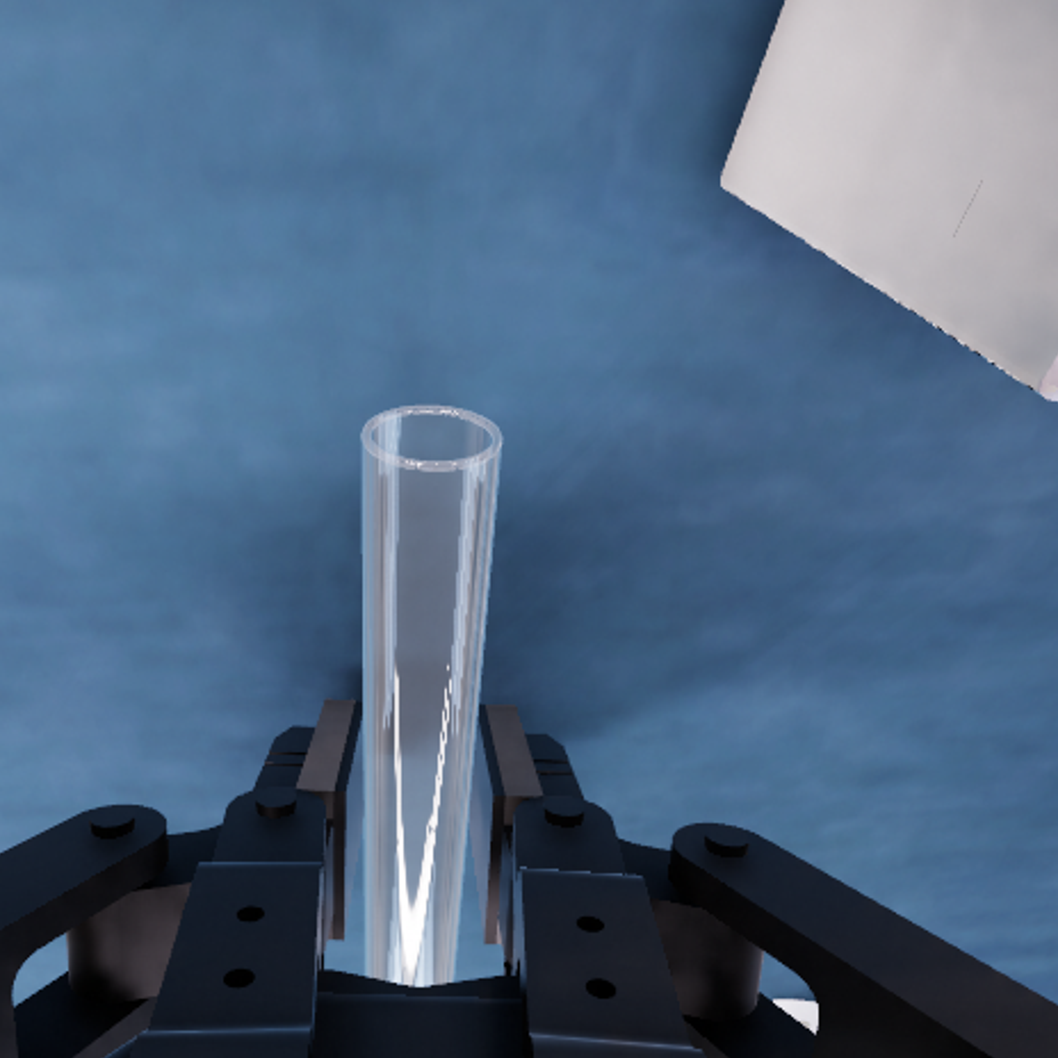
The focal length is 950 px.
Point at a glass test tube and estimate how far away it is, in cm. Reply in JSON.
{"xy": [413, 812], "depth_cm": 15.1}
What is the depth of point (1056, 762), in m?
0.183
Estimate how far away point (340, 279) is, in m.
0.124
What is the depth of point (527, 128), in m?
0.115
